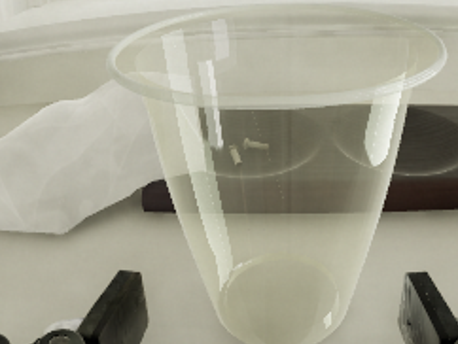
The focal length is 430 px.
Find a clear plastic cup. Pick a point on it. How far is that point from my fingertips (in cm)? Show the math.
Where the fingertips would meet: at (272, 281), depth: about 14.5 cm
Clear plastic cup: at (315, 210), depth: about 10.6 cm
Forward = object depth - fingertip depth = 10.6 - 14.5 = -3.9 cm
Right of the fingertips: about 1.2 cm
Down from the fingertips: about -3.1 cm
Total distance = sqrt(forward^2 + right^2 + down^2) = sqrt((-3.9)^2 + 1.2^2 + (-3.1)^2) = 5.1 cm
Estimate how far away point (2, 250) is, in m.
0.197
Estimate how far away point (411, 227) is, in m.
0.214
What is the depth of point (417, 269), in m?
0.188
